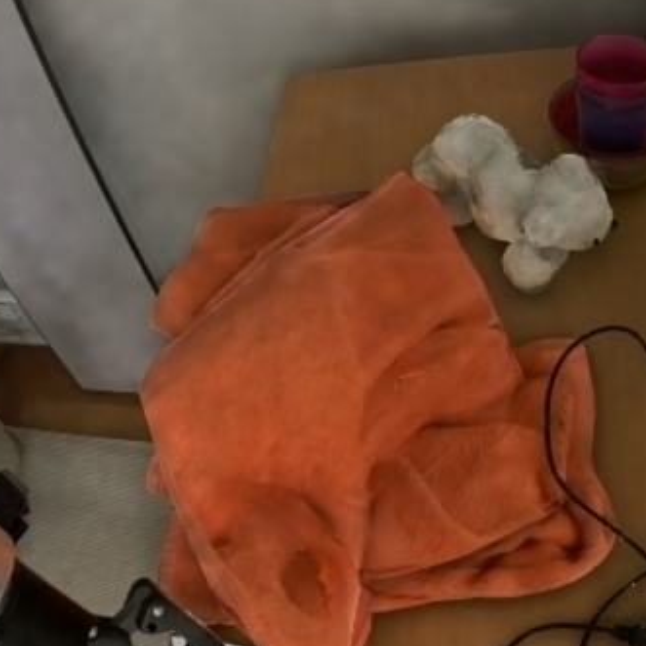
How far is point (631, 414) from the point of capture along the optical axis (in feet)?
1.520

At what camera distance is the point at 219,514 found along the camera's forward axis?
0.365m

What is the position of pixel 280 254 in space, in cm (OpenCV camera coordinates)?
(-2.9, -4.6, 46.6)

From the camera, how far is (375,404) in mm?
424

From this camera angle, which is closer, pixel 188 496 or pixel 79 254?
pixel 188 496

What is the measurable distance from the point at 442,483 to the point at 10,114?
856 millimetres

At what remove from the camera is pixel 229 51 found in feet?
2.912

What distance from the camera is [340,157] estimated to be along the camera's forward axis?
26.78 inches

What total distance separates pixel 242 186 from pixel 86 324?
0.469m

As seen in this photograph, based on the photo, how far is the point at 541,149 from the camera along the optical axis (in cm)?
62.7

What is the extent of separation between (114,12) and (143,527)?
96.4 cm

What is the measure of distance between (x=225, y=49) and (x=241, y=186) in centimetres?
27.9

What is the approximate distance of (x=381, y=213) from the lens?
0.479 metres

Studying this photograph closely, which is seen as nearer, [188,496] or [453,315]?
[188,496]

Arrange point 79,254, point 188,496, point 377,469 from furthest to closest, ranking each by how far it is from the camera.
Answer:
1. point 79,254
2. point 377,469
3. point 188,496

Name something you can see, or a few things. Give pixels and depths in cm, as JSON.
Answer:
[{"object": "orange towel", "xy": [367, 486], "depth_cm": 42.1}, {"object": "black power cord", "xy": [635, 635], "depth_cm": 36.6}]

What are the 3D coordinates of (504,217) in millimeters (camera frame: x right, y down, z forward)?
(141, -79, 519)

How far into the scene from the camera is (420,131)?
67.7 centimetres
